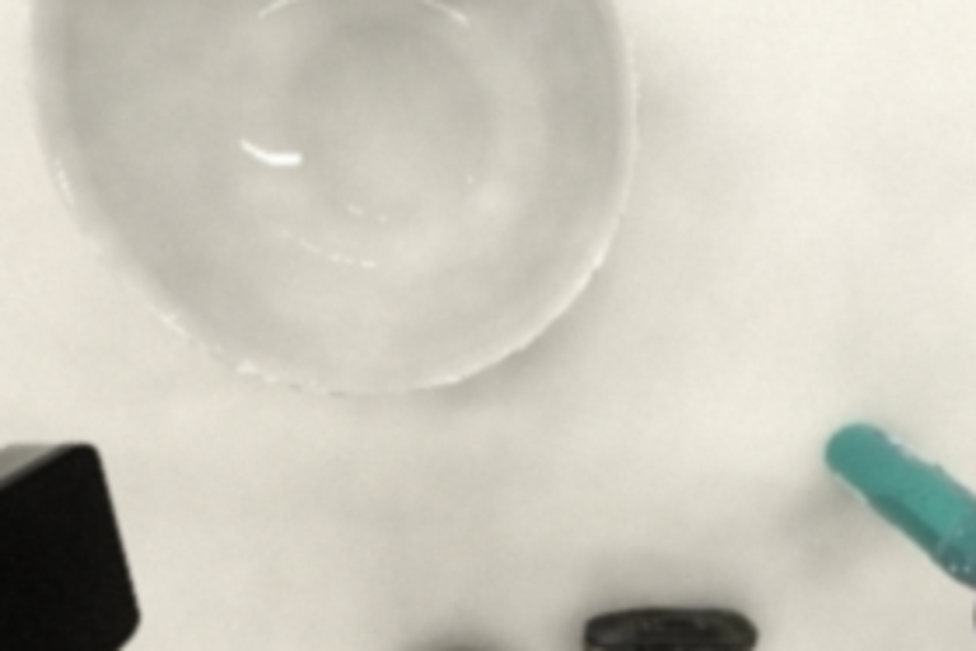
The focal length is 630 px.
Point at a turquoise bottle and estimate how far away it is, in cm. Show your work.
Position in the image: (869, 470)
Endpoints: (892, 528), (942, 469)
Span in the image = √((942 - 892)² + (528 - 469)²) = 77 px
True span ≈ 3.2 cm
Distance = focal length × true span / span in the image = 630 × 3.2 / 77 = 26.2 cm
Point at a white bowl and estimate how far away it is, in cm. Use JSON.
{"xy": [456, 61], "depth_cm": 22.7}
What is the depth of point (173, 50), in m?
0.19
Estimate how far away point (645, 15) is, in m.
0.24
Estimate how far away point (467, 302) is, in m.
0.22
